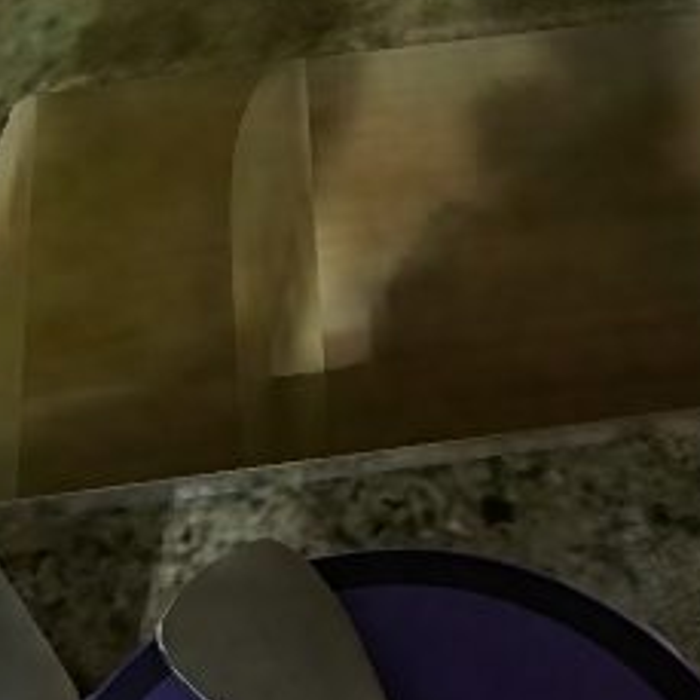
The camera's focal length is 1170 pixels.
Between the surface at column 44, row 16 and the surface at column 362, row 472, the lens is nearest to the surface at column 362, row 472.
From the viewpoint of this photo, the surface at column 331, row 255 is 563 millimeters away.
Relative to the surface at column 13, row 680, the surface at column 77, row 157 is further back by 336 millimeters.
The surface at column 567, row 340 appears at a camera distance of 528 millimeters.
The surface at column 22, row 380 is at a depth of 532 millimeters.
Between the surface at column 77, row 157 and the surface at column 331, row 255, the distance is 153 millimeters.
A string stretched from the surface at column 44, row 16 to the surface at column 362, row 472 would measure 441 millimeters.
